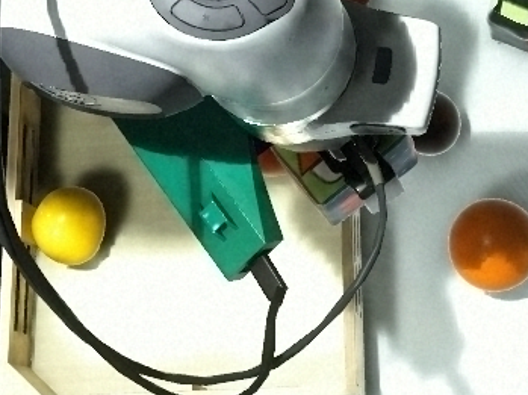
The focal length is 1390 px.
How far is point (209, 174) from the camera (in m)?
0.797
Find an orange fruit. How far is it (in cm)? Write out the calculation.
Position in the image: (512, 248)
Opposite edges: (460, 211), (527, 278)
Apparent size = √((527 - 460)² + (278 - 211)²) = 95 px
Actual size ≈ 7.1 cm
Distance from the camera = focal length · actual size / apparent size = 1390 · 7.1 / 95 = 103.9 cm
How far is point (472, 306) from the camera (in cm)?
110.7
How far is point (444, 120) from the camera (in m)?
1.108
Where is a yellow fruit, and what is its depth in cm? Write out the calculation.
Position in the image: (58, 218)
Opposite edges: (68, 186), (68, 264)
Apparent size = 264 - 186 = 78 px
Actual size ≈ 6.2 cm
Distance from the camera = focal length · actual size / apparent size = 1390 · 6.2 / 78 = 110.5 cm
